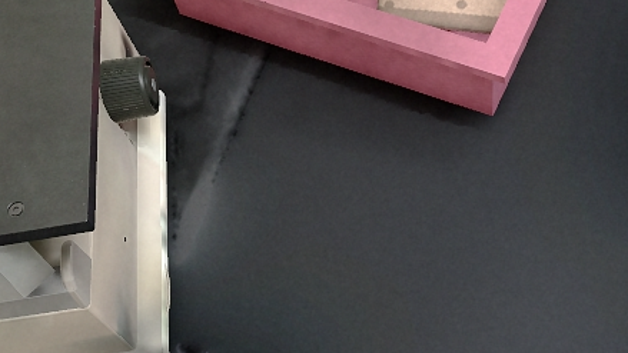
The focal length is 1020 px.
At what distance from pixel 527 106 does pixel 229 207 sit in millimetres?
231

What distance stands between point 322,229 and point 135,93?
15.9 centimetres

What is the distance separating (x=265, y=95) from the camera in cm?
78.4

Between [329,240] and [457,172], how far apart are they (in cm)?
10.4

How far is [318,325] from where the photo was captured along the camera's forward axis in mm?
686

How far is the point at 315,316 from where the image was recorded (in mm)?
690

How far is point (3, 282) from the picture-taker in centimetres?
56.9

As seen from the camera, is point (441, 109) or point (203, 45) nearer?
point (441, 109)

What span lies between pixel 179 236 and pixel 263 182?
7.1cm

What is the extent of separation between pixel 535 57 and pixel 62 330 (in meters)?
0.394

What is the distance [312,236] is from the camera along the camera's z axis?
0.719 m

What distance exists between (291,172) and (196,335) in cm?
13.6

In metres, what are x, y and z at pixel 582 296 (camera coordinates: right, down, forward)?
(0.179, 0.080, 0.667)

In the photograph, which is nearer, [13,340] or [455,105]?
[13,340]

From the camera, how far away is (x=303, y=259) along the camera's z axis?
712 millimetres

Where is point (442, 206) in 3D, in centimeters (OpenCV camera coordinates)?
(9.1, 2.1, 71.5)

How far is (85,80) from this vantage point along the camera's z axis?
22.49 inches

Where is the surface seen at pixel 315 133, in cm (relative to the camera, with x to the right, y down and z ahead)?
(0.1, -3.2, 76.1)

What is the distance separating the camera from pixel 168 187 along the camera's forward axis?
0.757 m

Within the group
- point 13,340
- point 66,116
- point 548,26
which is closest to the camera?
point 66,116

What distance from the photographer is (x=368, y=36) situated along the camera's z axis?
704mm

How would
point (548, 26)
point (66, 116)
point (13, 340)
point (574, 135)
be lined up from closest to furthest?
point (66, 116) → point (13, 340) → point (574, 135) → point (548, 26)
